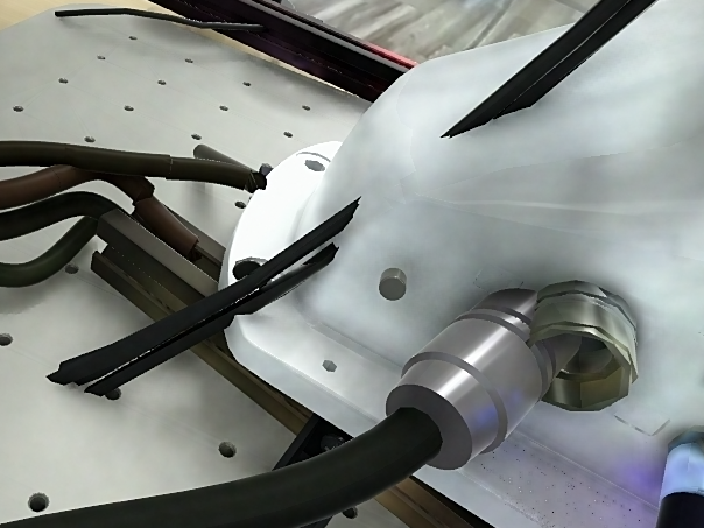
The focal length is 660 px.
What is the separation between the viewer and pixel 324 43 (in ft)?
1.32

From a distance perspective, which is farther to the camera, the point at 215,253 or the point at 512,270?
the point at 215,253

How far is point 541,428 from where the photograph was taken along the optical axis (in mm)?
188

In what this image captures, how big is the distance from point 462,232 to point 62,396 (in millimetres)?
119

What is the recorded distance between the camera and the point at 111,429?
179mm

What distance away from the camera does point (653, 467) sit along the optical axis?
183mm

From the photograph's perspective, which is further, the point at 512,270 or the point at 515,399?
the point at 512,270

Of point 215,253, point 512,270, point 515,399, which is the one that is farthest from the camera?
point 215,253

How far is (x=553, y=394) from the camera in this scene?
6.34 inches

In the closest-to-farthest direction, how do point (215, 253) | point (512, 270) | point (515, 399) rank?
point (515, 399) → point (512, 270) → point (215, 253)

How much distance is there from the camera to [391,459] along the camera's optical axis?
0.14 metres

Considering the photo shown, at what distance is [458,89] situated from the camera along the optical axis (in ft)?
0.61

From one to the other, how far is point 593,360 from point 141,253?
0.13 metres

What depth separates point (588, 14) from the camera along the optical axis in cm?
16.0

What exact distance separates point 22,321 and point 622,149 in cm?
17.0

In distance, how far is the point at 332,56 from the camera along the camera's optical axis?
0.41 metres

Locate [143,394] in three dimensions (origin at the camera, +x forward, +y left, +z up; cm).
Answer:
(19.3, 6.4, -4.0)

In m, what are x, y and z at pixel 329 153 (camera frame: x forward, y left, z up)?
(0.276, 0.011, 0.046)

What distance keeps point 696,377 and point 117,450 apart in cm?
14.2

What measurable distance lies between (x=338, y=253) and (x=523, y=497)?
0.07m

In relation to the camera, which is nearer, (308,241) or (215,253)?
(308,241)

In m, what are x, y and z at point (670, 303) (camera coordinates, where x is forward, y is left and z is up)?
(0.160, -0.066, -0.008)

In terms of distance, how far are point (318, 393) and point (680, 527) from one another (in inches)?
3.14
